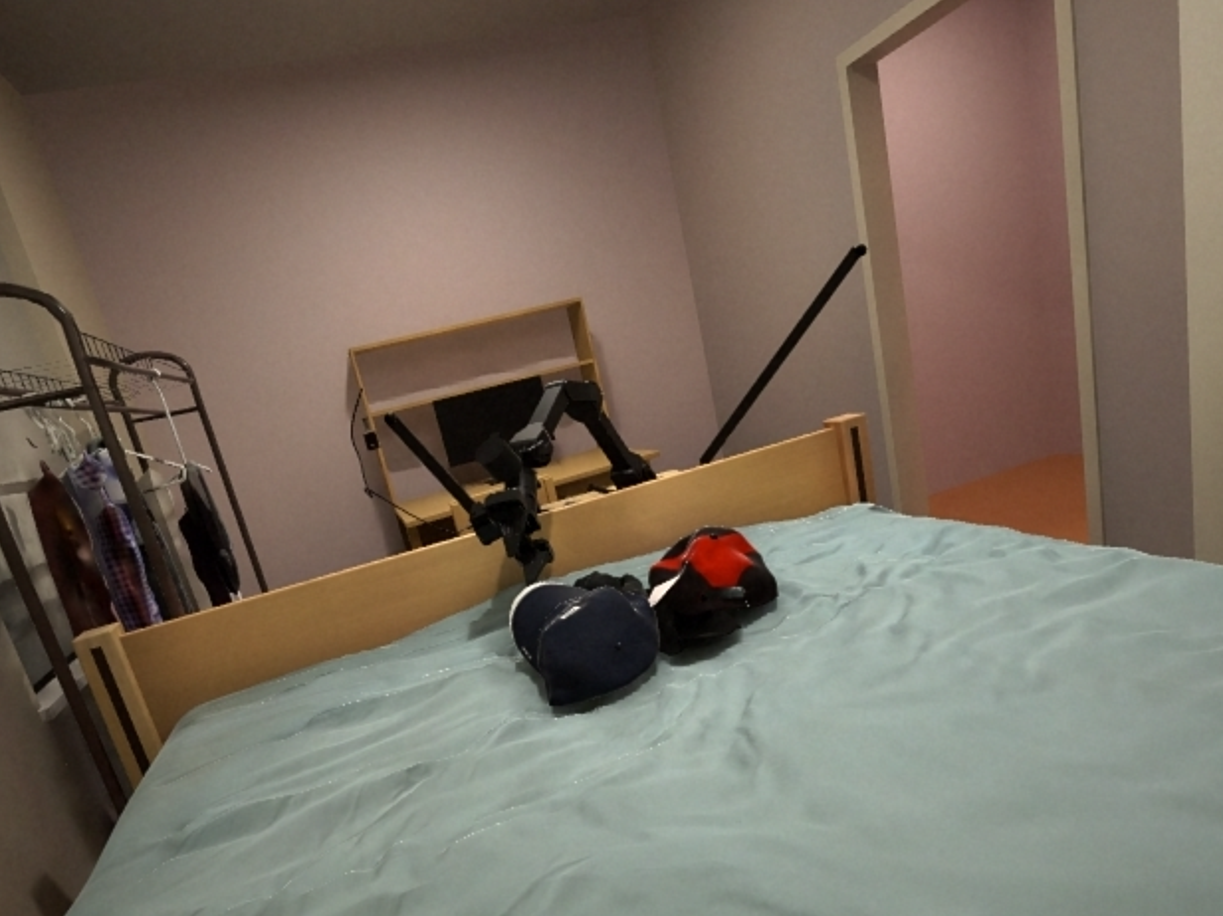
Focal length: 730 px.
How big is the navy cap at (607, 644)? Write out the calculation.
True size: about 22.1 cm
Edges: (515, 644), (660, 644)
Size in the image = 660 - 515 = 145 px
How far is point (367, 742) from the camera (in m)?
1.02
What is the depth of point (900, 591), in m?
1.10
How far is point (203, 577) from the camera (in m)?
2.16
